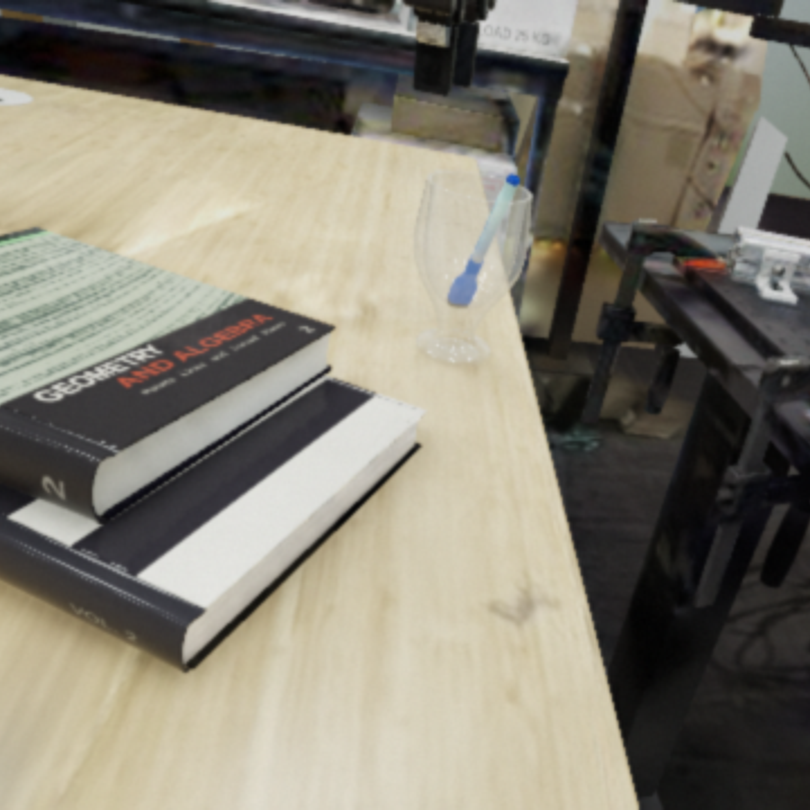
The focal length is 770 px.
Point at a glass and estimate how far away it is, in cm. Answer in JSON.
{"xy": [464, 237], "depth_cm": 54.0}
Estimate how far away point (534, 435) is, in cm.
53.8
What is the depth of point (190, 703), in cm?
30.8
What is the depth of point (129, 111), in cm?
108.8
